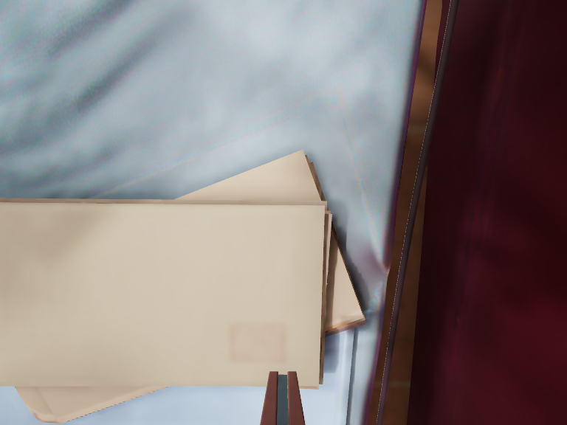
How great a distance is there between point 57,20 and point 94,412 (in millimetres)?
266

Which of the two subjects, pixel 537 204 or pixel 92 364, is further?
pixel 537 204

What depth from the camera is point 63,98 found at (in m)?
0.183

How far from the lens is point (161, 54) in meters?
0.183

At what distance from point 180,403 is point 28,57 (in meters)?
0.254

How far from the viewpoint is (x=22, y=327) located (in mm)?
183

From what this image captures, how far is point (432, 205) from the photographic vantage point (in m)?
0.604

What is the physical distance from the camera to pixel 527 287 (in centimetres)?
37.2

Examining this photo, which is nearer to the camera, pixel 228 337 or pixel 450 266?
pixel 228 337

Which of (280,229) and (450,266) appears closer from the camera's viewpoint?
(280,229)

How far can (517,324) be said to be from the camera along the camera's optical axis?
390mm

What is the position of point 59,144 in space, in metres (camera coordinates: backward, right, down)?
(-0.190, -0.144, -0.043)

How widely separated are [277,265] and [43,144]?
0.168 metres

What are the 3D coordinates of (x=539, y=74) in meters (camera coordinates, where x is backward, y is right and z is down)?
(-0.347, 0.301, -0.163)

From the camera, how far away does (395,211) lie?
0.650 ft

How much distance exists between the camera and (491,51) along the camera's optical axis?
42.7 cm

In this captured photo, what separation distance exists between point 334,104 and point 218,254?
118mm

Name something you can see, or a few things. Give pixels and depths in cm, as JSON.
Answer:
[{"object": "tan envelope", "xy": [286, 180], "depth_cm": 18.5}, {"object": "large paper sheet", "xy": [348, 364], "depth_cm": 21.7}]
